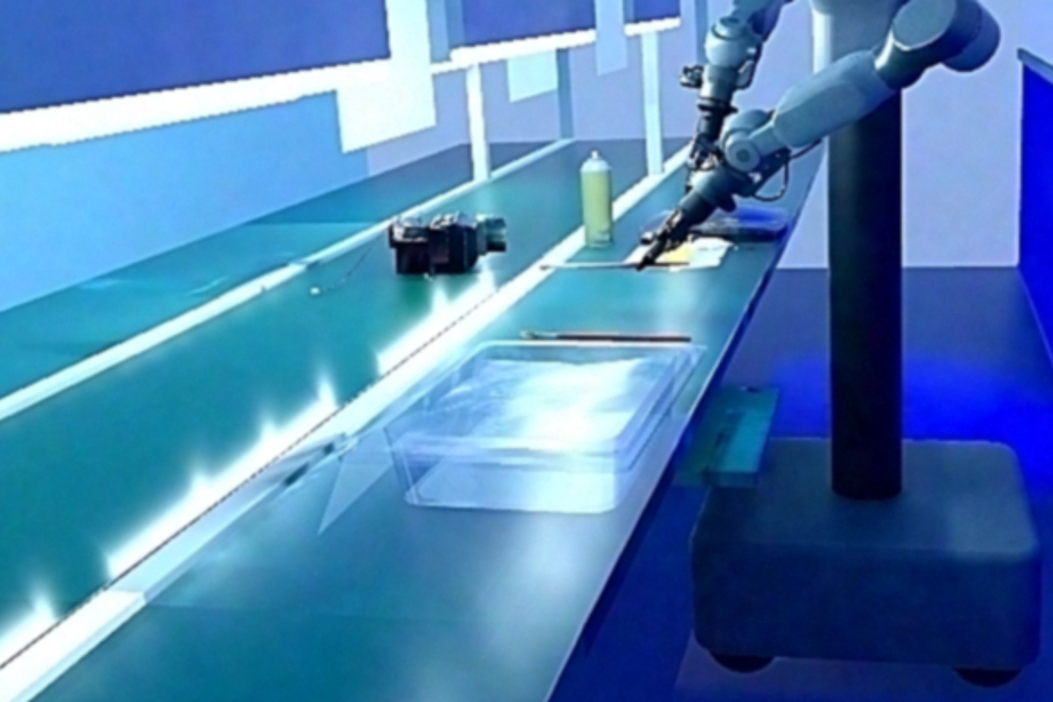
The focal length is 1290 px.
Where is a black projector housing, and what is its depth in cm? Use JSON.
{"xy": [422, 238], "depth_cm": 250.1}
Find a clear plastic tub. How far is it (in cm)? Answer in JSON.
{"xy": [557, 409], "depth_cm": 143.0}
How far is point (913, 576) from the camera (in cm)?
212.3
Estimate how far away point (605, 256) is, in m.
2.611
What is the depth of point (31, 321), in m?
2.306
